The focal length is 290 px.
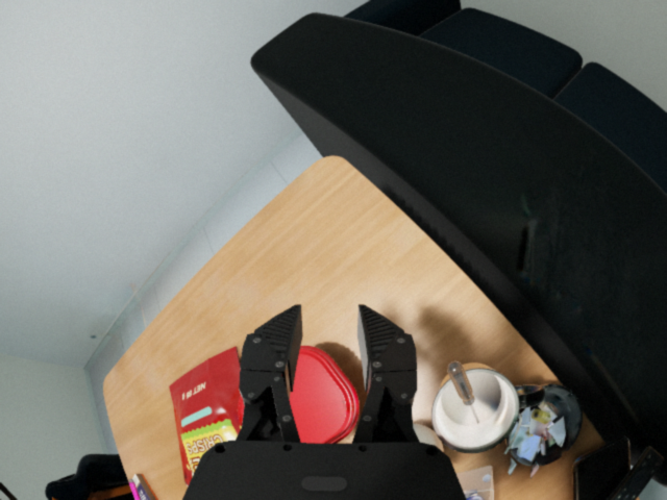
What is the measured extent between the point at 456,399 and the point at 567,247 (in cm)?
25.3

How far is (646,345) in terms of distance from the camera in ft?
0.703

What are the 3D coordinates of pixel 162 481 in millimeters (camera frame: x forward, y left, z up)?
(399, 360, -487)

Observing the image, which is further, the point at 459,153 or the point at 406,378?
the point at 459,153

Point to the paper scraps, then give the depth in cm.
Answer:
(535, 428), 22.4 cm

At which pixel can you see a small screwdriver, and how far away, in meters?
(453, 367), 0.192 meters

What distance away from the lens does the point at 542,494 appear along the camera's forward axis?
192 millimetres

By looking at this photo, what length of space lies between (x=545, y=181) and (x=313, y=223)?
0.366 m

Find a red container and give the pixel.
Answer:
[342, 375]

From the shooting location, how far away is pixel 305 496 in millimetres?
61

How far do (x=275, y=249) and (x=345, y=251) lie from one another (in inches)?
4.71

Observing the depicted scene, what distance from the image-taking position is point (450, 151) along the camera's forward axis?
1.411ft

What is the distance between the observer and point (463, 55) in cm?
48.8

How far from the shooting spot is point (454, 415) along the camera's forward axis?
27.3 centimetres

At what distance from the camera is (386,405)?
0.130m

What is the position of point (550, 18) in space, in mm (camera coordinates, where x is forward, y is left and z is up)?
(814, -1063, 1135)

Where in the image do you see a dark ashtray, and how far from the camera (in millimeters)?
[572,413], 207 millimeters

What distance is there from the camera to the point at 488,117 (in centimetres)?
42.0

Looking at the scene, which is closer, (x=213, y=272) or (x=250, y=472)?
(x=250, y=472)

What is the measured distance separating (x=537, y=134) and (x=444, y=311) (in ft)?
1.106

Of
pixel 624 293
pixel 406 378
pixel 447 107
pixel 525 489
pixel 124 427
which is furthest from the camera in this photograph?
pixel 124 427
